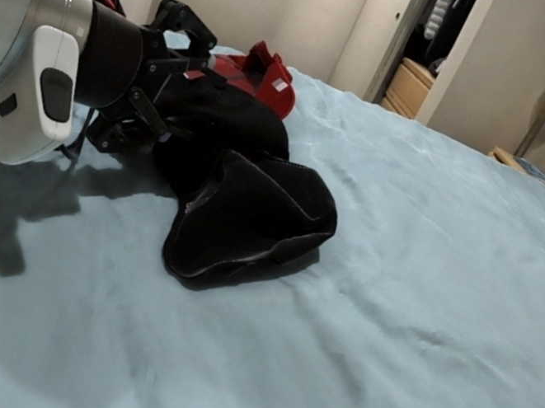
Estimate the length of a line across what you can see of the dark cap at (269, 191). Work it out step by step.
True size ~ 15.5 cm
Endpoints: (179, 202), (327, 185)
Apparent size = sqrt((327 - 179)**2 + (202 - 185)**2) = 149 px
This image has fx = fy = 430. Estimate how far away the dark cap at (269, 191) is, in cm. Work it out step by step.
Depth = focal length * true size / apparent size = 430 * 15.5 / 149 = 44.7 cm
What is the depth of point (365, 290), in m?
0.40
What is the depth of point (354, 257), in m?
0.45
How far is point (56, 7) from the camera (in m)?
0.21
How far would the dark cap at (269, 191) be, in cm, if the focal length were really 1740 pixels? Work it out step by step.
Depth = focal length * true size / apparent size = 1740 * 15.5 / 149 = 181.0 cm
